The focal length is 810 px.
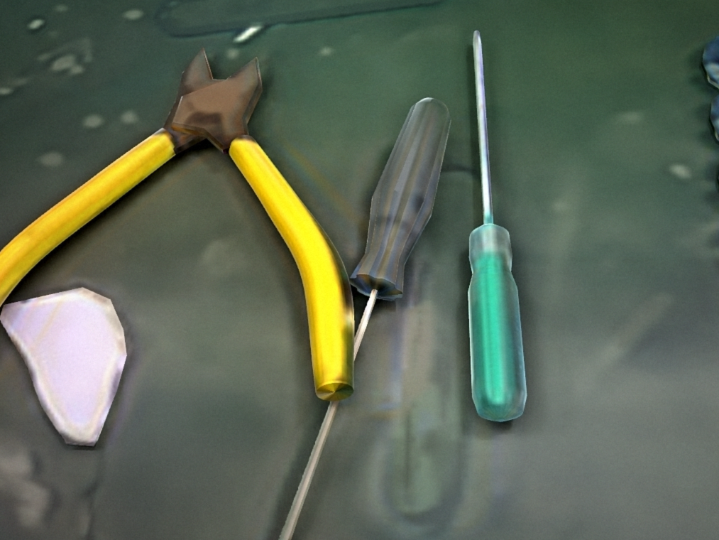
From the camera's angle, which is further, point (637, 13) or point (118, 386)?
point (637, 13)

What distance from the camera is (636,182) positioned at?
224 millimetres

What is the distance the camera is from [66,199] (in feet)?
0.74

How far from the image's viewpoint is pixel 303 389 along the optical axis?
200mm

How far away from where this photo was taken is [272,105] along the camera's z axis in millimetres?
250

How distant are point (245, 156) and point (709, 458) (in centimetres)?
14.0

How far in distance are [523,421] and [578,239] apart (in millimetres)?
54

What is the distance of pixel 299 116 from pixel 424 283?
2.76 inches

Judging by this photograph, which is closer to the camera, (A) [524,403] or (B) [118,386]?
(A) [524,403]

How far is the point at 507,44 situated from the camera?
0.26m

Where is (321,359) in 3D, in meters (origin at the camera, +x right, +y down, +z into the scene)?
(-0.009, 0.021, 0.187)

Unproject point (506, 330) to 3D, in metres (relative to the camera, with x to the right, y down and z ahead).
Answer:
(0.035, 0.014, 0.190)

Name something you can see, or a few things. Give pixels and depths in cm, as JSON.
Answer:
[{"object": "dark grey handled screwdriver", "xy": [420, 175], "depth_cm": 21.1}, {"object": "white scrap", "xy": [87, 357], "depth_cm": 20.8}, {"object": "green handled screwdriver", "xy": [490, 336], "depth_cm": 19.0}, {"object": "yellow handled cutting pliers", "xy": [316, 266], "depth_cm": 20.1}]

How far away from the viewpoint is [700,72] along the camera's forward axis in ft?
0.80

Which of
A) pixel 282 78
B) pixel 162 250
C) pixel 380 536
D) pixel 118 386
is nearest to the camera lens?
pixel 380 536

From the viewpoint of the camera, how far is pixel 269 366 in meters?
0.20

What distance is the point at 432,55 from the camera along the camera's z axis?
0.26 meters
